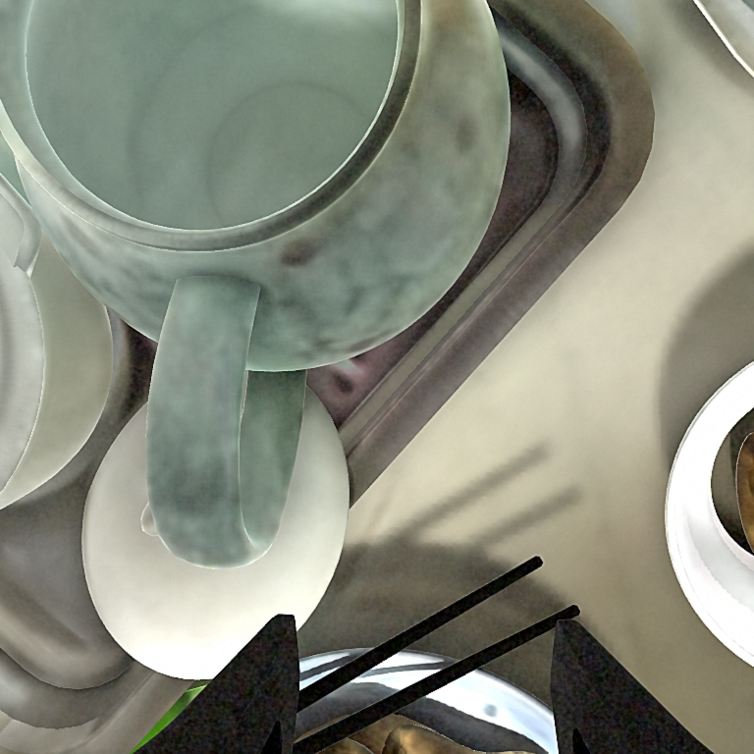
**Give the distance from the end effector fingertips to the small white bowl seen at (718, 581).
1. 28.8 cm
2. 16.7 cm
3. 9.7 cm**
2

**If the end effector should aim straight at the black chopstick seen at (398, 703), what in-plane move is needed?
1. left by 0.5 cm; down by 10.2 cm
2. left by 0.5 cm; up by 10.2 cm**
1

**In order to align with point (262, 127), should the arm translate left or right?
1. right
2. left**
2

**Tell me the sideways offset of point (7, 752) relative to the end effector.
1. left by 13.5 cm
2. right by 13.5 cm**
1

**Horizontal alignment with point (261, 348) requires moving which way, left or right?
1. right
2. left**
2

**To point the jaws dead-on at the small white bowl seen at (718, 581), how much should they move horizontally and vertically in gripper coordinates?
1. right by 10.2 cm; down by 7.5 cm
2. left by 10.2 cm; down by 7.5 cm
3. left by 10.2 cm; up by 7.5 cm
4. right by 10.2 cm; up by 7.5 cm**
1

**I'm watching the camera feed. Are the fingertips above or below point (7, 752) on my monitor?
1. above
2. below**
1

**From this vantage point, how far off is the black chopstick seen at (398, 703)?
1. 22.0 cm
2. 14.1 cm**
1

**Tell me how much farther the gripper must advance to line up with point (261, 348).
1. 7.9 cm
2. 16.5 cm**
1

